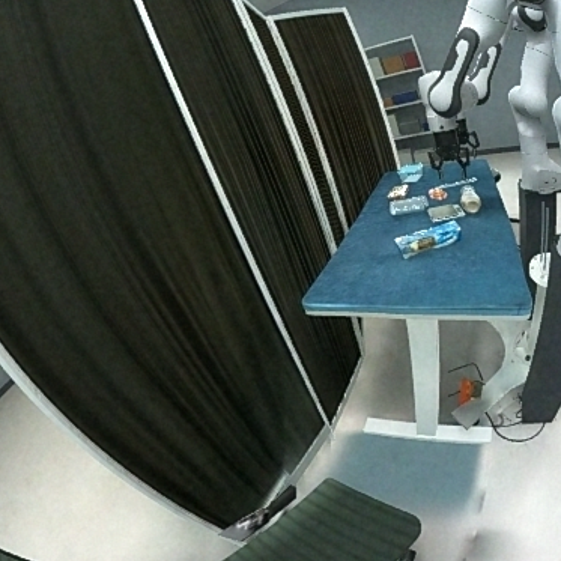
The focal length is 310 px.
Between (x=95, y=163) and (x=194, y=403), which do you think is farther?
(x=194, y=403)

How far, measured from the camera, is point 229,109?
748mm

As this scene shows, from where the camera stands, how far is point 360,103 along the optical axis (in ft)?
4.86

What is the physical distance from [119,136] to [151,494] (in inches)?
30.51

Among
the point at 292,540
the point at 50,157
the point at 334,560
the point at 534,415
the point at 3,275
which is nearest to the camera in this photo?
the point at 3,275

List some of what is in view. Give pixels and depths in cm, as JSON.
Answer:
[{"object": "blue long package", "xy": [408, 241], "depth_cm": 82.4}]

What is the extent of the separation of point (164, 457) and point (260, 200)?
2.369 feet

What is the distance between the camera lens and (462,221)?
888 millimetres

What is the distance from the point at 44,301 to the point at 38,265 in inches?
2.45

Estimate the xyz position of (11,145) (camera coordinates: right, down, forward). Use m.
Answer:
(-0.448, -0.220, 0.337)

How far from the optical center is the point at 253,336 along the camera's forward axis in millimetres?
800

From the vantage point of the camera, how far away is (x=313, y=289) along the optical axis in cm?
89.1

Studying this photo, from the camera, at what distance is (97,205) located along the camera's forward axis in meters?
0.48

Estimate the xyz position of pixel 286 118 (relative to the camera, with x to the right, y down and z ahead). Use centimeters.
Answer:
(2.5, -57.5, 98.9)

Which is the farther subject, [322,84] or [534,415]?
[322,84]

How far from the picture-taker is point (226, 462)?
29.36 inches

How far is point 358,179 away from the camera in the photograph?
63.97 inches

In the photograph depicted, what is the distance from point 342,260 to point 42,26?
1014 millimetres
